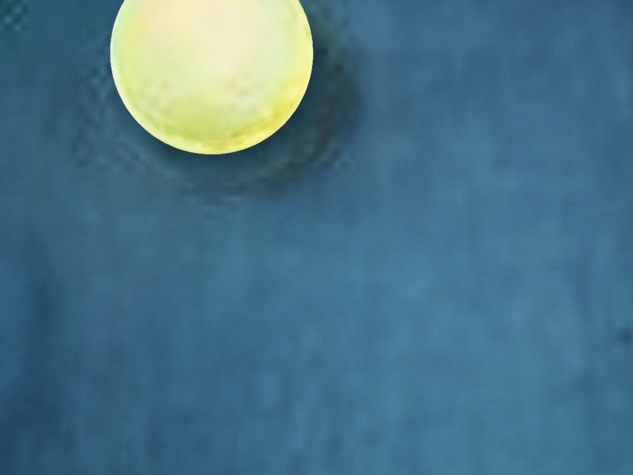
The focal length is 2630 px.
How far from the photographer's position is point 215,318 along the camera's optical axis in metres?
0.876

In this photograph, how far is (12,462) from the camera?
2.801 ft

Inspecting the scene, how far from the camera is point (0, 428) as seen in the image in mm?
859

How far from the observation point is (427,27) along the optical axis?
925 mm

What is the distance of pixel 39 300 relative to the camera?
87.9cm

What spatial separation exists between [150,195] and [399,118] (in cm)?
9.0

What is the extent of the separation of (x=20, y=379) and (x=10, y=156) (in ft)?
0.274

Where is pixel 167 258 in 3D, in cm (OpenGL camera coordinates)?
(-5.0, -0.7, -88.6)

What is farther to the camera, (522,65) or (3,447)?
(522,65)

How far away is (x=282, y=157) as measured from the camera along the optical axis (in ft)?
2.960

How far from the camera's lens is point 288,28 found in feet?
2.825

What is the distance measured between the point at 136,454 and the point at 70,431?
2.3 cm

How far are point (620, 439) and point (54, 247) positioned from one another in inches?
7.87

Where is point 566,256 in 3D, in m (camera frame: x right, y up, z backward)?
(0.084, -0.006, -0.884)

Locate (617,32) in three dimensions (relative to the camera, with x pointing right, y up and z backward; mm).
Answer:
(106, 72, -923)

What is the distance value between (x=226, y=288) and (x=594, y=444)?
0.133m

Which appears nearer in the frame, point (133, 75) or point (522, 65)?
point (133, 75)

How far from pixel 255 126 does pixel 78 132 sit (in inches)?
2.96

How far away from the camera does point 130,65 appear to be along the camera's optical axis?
0.861 metres

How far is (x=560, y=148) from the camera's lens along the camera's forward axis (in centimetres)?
90.3
